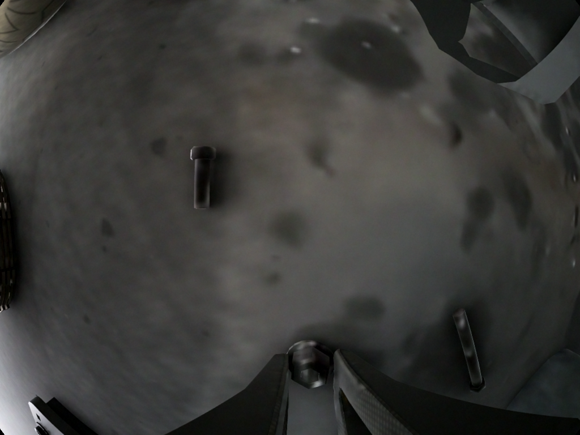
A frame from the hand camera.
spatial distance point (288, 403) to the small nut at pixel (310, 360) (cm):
1.7
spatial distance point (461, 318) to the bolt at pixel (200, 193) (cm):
10.6
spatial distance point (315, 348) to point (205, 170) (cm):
7.1
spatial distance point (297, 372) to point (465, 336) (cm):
6.9
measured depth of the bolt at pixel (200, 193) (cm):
7.5
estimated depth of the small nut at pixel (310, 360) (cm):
7.2
